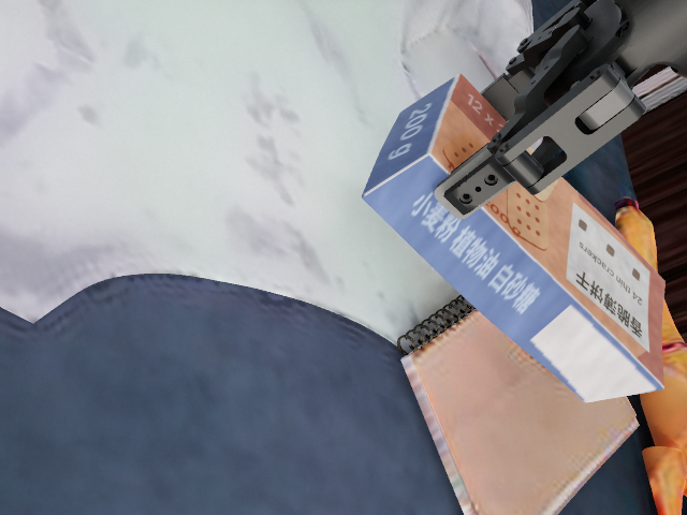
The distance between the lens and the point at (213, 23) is 0.433 metres.
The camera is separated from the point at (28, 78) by 0.341 metres.
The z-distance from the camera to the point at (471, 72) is 0.605 metres.
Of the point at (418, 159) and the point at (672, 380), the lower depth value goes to the point at (418, 159).
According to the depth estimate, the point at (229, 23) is 0.442 metres from the camera.
